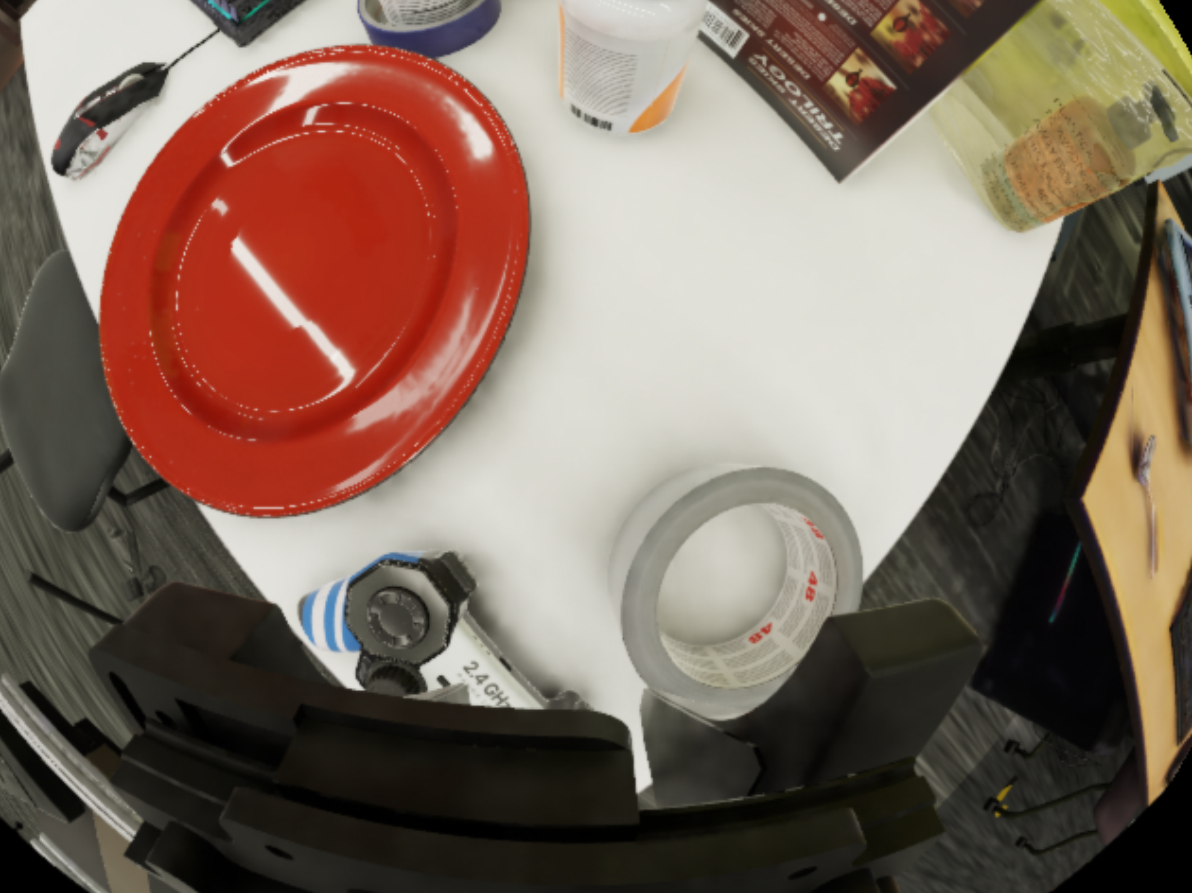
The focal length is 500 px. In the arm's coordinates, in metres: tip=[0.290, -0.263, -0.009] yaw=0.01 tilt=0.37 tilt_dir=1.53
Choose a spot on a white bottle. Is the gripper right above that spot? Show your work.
White bottle: at (619, 91)
Spot straight below the gripper: (555, 619)
Gap right in the image ≈ 0.026 m
Gap up in the image ≈ 0.239 m
Image right, in the arm's axes = (cos(yaw), sin(yaw)) = (cos(0.01), sin(0.01)) = (1.000, 0.010)
Image up, in the arm's axes = (-sin(yaw), cos(yaw)) = (-0.010, 1.000)
Move = gap right × image right + gap up × image up = 0.026 × (1.000, 0.010) + 0.239 × (-0.010, 1.000) = (0.024, 0.239) m
Target = tip + move = (0.290, -0.263) + (0.024, 0.239) = (0.314, -0.024) m
Length of the move = √(0.024² + 0.239²) = 0.240 m
Lined up (within 0.02 m)? 0.240 ≥ 0.02, so no
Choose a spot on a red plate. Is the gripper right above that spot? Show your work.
Red plate: at (358, 258)
Spot straight below the gripper: (555, 619)
Gap right in the image ≈ -0.099 m
Gap up in the image ≈ 0.170 m
Image right, in the arm's axes = (cos(yaw), sin(yaw)) = (cos(0.01), sin(0.01)) = (1.000, 0.010)
Image up, in the arm's axes = (-sin(yaw), cos(yaw)) = (-0.010, 1.000)
Move = gap right × image right + gap up × image up = -0.099 × (1.000, 0.010) + 0.170 × (-0.010, 1.000) = (-0.101, 0.169) m
Target = tip + move = (0.290, -0.263) + (-0.101, 0.169) = (0.189, -0.094) m
Length of the move = √((-0.101)² + 0.169²) = 0.197 m
Lined up (within 0.02 m)? 0.197 ≥ 0.02, so no
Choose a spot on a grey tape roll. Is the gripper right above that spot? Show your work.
Grey tape roll: at (714, 670)
Spot straight below the gripper: (555, 619)
Gap right in the image ≈ 0.068 m
Gap up in the image ≈ -0.016 m
Image right, in the arm's axes = (cos(yaw), sin(yaw)) = (cos(0.01), sin(0.01)) = (1.000, 0.010)
Image up, in the arm's axes = (-sin(yaw), cos(yaw)) = (-0.010, 1.000)
Move = gap right × image right + gap up × image up = 0.068 × (1.000, 0.010) + (-0.016) × (-0.010, 1.000) = (0.068, -0.015) m
Target = tip + move = (0.290, -0.263) + (0.068, -0.015) = (0.358, -0.278) m
Length of the move = √(0.068² + (-0.015)²) = 0.070 m
Lined up (within 0.02 m)? 0.070 ≥ 0.02, so no
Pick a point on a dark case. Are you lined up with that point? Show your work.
Dark case: at (897, 0)
Spot straight below the gripper: (555, 619)
Gap right in the image ≈ 0.156 m
Gap up in the image ≈ 0.281 m
Image right, in the arm's axes = (cos(yaw), sin(yaw)) = (cos(0.01), sin(0.01)) = (1.000, 0.010)
Image up, in the arm's axes = (-sin(yaw), cos(yaw)) = (-0.010, 1.000)
Move = gap right × image right + gap up × image up = 0.156 × (1.000, 0.010) + 0.281 × (-0.010, 1.000) = (0.153, 0.283) m
Target = tip + move = (0.290, -0.263) + (0.153, 0.283) = (0.443, 0.020) m
Length of the move = √(0.153² + 0.283²) = 0.322 m
Lined up (within 0.02 m)? 0.322 ≥ 0.02, so no
